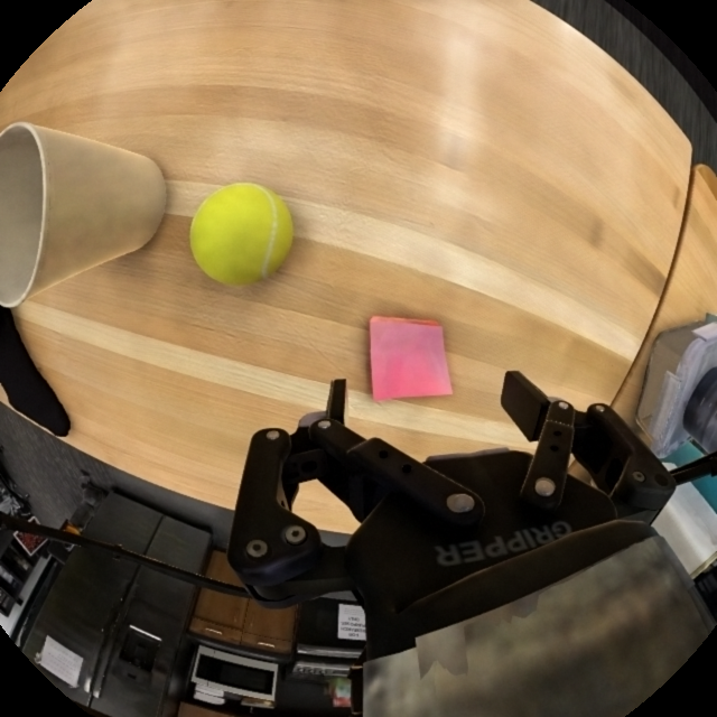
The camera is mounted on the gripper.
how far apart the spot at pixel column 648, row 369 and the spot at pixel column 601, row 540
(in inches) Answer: ~14.7 in.
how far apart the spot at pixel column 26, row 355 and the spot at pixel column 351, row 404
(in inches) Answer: ~15.6 in.
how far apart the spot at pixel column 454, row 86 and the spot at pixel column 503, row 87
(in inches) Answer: ~1.6 in.
